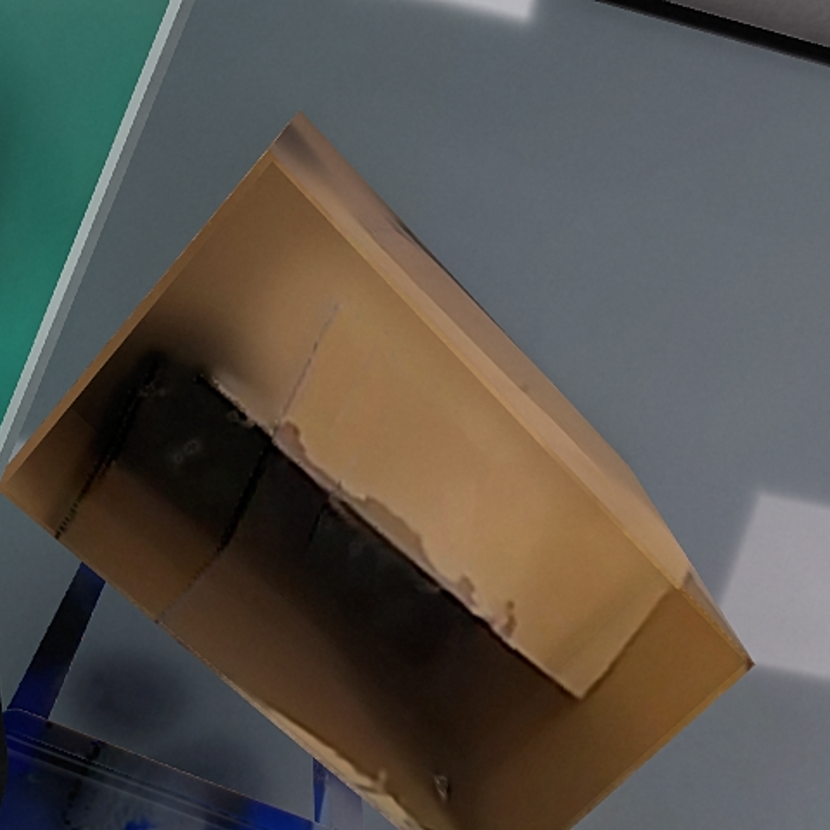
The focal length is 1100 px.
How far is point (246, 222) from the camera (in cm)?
81.6
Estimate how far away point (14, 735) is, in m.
0.75
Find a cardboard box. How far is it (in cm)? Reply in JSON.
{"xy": [419, 638], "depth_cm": 93.1}
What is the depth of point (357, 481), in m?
0.88
